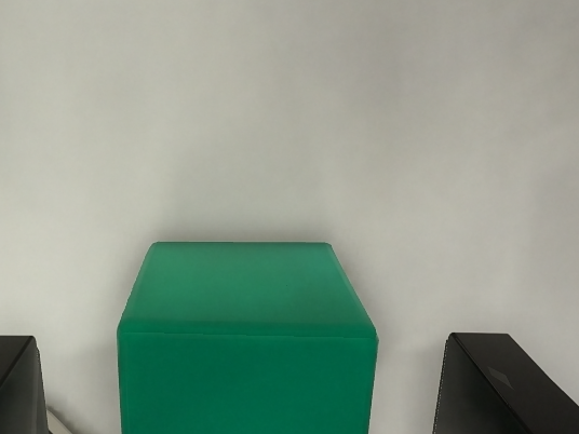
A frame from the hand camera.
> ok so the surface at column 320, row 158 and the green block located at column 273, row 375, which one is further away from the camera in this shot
the surface at column 320, row 158
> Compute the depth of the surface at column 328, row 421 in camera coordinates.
6.4 cm
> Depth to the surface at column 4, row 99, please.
7.8 cm
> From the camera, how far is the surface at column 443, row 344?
9.8 cm
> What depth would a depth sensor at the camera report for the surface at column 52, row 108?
7.9 cm
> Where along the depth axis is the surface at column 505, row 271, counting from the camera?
9.6 cm
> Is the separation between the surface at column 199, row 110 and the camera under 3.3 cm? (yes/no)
no
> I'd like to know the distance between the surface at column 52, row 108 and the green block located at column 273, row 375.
5.0 cm
